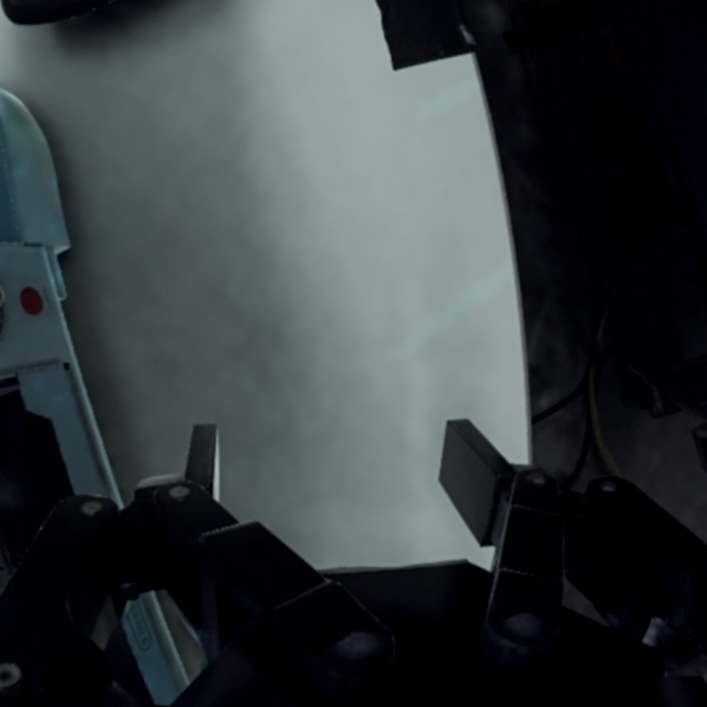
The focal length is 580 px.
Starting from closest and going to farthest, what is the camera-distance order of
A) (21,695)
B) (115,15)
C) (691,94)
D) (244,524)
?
(21,695) < (244,524) < (691,94) < (115,15)

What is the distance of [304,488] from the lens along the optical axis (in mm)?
249

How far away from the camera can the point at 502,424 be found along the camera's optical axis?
8.77 inches

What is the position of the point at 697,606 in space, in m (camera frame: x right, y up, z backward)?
(0.065, -0.043, -0.086)

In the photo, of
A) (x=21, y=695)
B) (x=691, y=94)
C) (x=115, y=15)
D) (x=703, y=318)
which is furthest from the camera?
(x=703, y=318)

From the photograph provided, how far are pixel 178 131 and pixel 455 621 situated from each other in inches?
9.28

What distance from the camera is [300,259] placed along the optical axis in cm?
23.7

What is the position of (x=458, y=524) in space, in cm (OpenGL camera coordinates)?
(4.5, -7.0, -23.2)

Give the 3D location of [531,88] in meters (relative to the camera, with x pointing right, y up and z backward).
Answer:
(0.320, 0.445, -0.893)

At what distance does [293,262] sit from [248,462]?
0.09 metres

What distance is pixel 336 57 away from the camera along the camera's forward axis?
222mm

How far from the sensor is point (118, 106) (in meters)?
0.25

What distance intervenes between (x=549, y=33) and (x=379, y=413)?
0.24 metres

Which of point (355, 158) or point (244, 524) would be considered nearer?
point (244, 524)

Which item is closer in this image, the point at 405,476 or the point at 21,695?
the point at 21,695

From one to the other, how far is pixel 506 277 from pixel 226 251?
11.9cm

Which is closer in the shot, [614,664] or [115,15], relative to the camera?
[614,664]

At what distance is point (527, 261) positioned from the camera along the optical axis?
93.5 cm

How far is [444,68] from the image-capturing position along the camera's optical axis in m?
0.21

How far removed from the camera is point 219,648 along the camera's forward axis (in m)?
0.10

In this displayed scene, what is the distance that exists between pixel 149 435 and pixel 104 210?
4.55 inches

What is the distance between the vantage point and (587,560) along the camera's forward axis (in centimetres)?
12.9

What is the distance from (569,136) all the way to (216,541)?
97.1 cm
